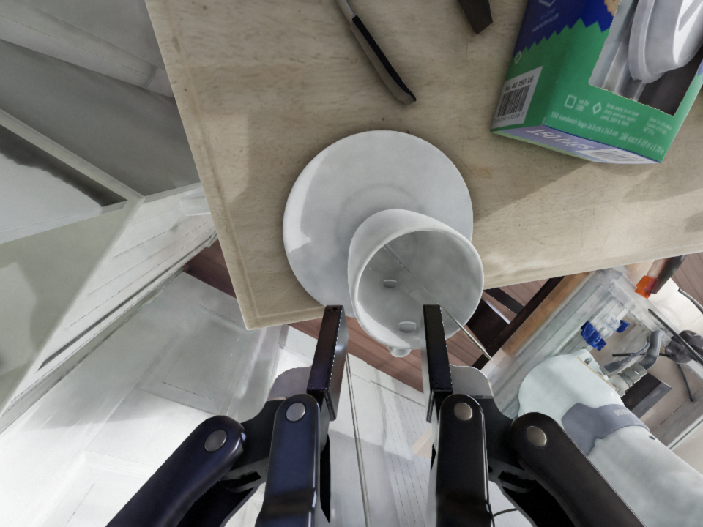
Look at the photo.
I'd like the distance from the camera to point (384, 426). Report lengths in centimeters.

117.1

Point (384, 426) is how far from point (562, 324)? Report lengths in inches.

35.9

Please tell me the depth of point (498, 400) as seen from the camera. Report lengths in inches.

20.6

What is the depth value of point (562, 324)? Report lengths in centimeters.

48.9

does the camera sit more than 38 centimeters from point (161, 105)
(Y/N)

Y.

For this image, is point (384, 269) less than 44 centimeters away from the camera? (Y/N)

Y.

